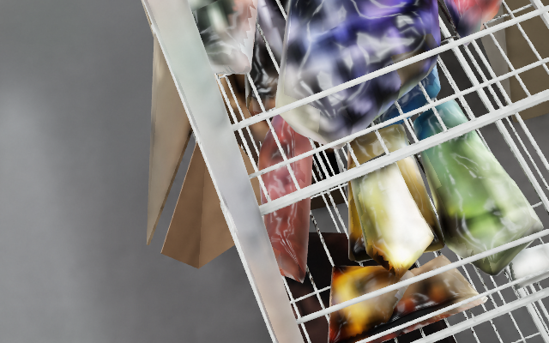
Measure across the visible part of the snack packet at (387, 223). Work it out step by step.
Physical size ≈ 7.7 cm
Edges: (348, 238), (432, 207)
Apparent size = √((432 - 348)² + (238 - 207)²) = 90 px
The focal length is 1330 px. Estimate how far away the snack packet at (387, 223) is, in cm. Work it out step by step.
Distance from the camera = focal length × physical size / apparent size = 1330 × 7.7 / 90 = 113.8 cm
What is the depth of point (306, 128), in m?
0.885
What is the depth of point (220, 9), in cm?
95.8
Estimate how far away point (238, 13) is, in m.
0.955
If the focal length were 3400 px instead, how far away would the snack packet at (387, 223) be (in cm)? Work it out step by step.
Distance from the camera = focal length × physical size / apparent size = 3400 × 7.7 / 90 = 290.9 cm
